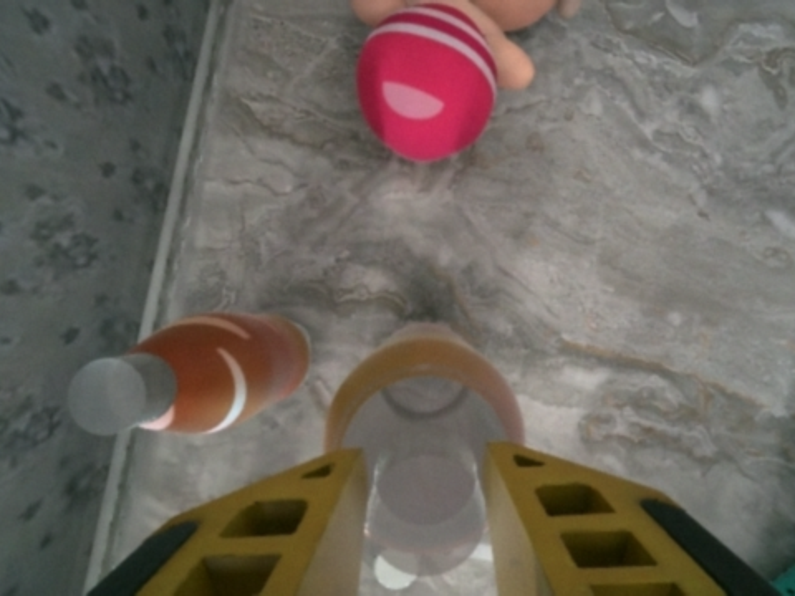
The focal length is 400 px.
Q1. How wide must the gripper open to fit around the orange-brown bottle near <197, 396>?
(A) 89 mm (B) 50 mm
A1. B

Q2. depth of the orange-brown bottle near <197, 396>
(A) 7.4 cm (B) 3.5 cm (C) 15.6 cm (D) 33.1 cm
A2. C

